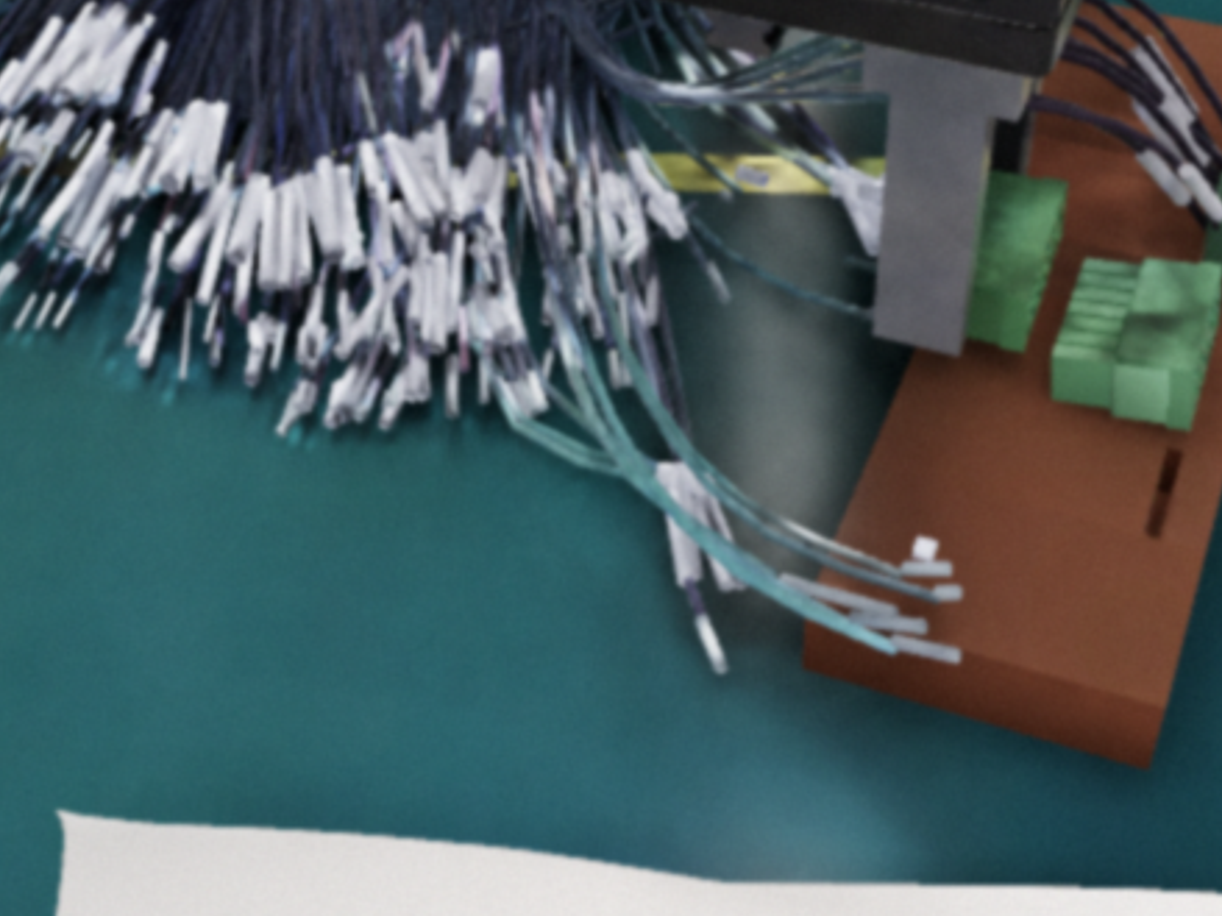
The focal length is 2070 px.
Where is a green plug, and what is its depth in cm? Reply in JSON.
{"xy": [1109, 354], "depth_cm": 30.8}
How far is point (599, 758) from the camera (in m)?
0.29
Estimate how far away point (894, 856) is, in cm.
27.7
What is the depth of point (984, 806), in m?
0.28
